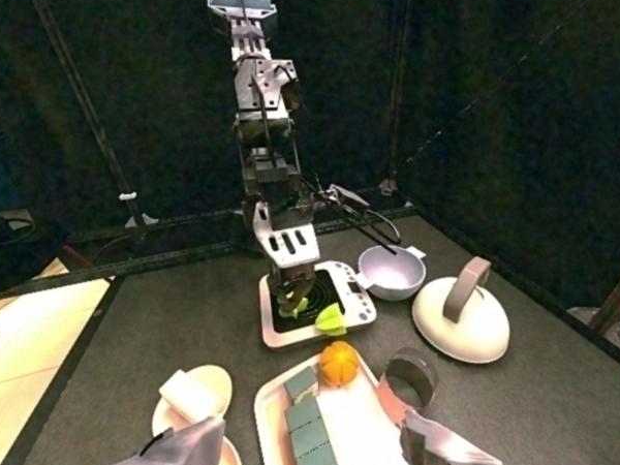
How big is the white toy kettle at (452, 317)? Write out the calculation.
Physical size ~ 12.2 cm
Opposite edges: (418, 327), (500, 304)
Size in the image = sqrt((500 - 418)**2 + (327 - 304)**2) = 85 px
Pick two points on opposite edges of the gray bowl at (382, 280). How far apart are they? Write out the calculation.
Physical size ~ 12.2 cm
Opposite edges: (358, 273), (425, 273)
Size in the image = 425 - 358 = 67 px
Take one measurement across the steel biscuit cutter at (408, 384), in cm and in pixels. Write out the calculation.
Physical size ~ 8.4 cm
Opposite edges: (391, 419), (424, 353)
Size in the image = sqrt((424 - 391)**2 + (419 - 353)**2) = 74 px
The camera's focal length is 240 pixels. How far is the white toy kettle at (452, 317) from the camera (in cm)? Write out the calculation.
Distance = focal length * physical size / size in the image = 240 * 12.2 / 85 = 34.4 cm
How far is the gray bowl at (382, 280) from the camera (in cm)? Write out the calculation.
Distance = focal length * physical size / size in the image = 240 * 12.2 / 67 = 43.7 cm
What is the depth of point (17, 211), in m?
0.859
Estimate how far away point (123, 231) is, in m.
0.649
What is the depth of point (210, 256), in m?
0.565
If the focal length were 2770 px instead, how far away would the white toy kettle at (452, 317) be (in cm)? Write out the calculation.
Distance = focal length * physical size / size in the image = 2770 * 12.2 / 85 = 397.6 cm
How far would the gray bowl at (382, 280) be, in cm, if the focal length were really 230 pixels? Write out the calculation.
Distance = focal length * physical size / size in the image = 230 * 12.2 / 67 = 41.9 cm
